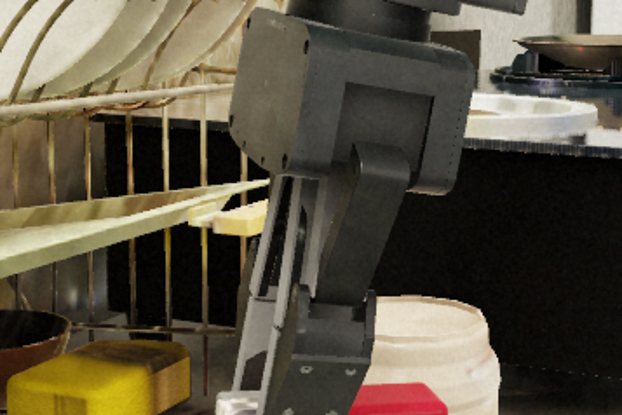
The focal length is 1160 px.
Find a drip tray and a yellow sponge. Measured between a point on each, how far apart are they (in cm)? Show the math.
Drip tray: pixel (0, 239), depth ≈ 61.6 cm
Yellow sponge: pixel (121, 387), depth ≈ 60.2 cm
Difference in the image plane ≈ 10.2 cm
Depth difference = 61.6 − 60.2 = 1.4 cm
Distance = √(difference in the image plane² + depth difference²) = √(10.2² + 1.4²) = 10.3 cm
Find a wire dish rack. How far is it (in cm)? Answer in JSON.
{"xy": [21, 110], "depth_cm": 43.5}
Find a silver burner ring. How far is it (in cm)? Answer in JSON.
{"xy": [532, 108], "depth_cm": 86.3}
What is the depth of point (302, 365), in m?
0.355
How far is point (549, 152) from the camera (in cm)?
63.4
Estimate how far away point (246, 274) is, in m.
0.408
